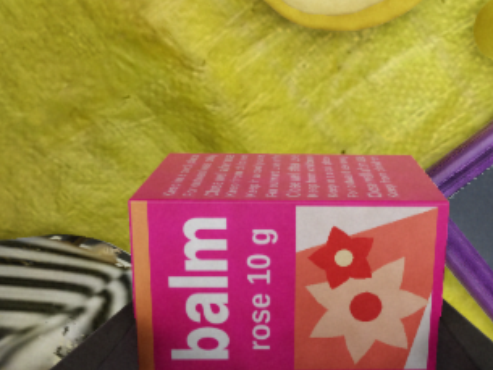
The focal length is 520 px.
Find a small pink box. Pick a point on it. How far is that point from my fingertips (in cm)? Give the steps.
Where the fingertips would meet: at (289, 317), depth ≈ 10.5 cm
Small pink box: at (301, 277), depth ≈ 8.9 cm
Forward = object depth − fingertip depth = 8.9 − 10.5 = -1.6 cm
Right of the fingertips ≈ 0.3 cm
Down from the fingertips ≈ -1.3 cm
Distance = √(forward² + right² + down²) = √((-1.6)² + 0.3² + (-1.3)²) = 2.1 cm
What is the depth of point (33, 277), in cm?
22.2
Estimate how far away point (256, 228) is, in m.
0.087
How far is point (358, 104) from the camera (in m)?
0.251
